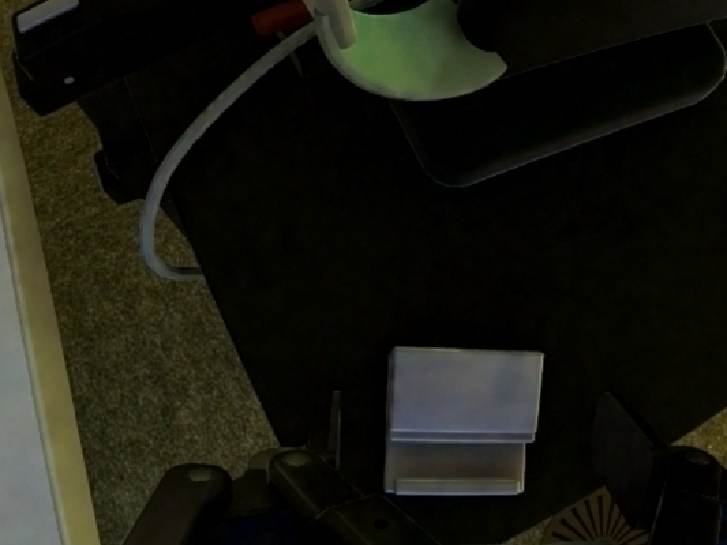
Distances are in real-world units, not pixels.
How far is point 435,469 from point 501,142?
0.318 feet

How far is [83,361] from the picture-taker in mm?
904

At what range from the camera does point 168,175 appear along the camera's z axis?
6.91 inches

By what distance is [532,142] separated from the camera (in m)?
0.173

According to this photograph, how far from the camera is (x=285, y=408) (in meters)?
0.181

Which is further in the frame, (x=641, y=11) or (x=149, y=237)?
(x=149, y=237)

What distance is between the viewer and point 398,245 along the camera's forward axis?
19.3 cm

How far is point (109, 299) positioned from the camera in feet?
3.041

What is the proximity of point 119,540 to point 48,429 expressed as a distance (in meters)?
0.793

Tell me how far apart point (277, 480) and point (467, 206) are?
0.117 m

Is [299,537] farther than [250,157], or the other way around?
[250,157]

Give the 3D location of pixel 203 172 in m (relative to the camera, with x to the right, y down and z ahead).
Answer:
(-0.052, -0.034, 0.196)

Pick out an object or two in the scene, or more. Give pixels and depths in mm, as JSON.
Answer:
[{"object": "cord", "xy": [274, 56], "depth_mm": 181}, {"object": "bracket", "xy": [460, 395], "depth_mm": 166}]

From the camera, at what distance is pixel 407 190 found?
197mm

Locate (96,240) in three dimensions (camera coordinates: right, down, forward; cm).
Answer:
(-44.0, -5.8, 94.6)

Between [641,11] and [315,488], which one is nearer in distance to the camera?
[315,488]

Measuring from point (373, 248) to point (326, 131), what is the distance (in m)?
0.043

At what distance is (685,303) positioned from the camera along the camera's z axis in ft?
0.631
